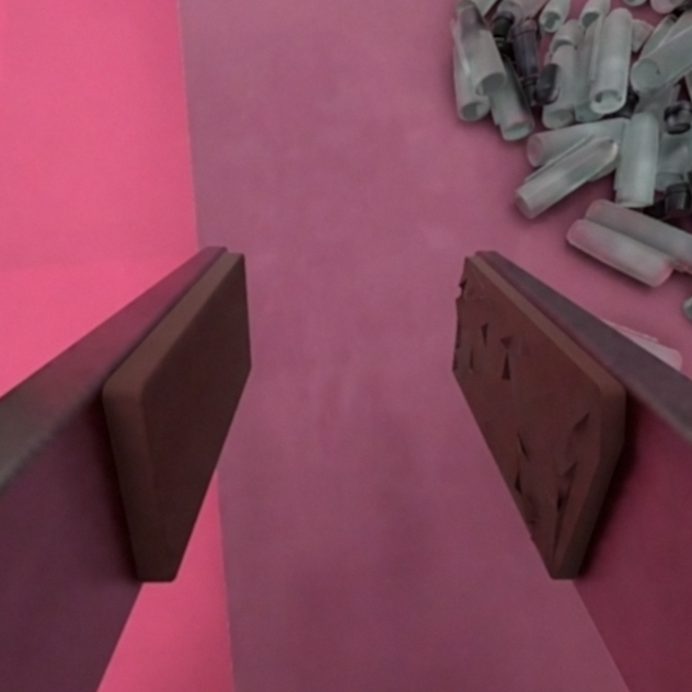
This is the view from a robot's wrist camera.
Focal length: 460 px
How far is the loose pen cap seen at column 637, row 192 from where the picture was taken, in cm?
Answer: approx. 14.8 cm
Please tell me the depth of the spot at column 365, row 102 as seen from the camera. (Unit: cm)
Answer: approx. 16.2 cm
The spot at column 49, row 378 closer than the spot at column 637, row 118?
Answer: yes
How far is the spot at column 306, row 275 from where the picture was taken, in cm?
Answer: approx. 15.3 cm
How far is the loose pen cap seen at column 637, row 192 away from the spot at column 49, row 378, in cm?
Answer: approx. 17.2 cm
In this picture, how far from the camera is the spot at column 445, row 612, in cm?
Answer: approx. 13.9 cm
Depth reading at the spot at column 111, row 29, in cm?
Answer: approx. 16.9 cm
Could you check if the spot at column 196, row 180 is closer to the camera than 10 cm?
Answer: no
